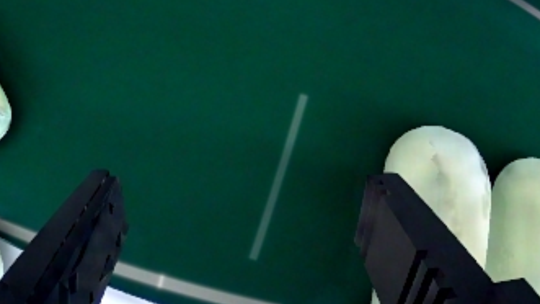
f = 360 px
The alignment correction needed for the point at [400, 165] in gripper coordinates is 5.5 centimetres to the right and 1.2 centimetres down.
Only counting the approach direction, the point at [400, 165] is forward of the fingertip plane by 4.6 centimetres.
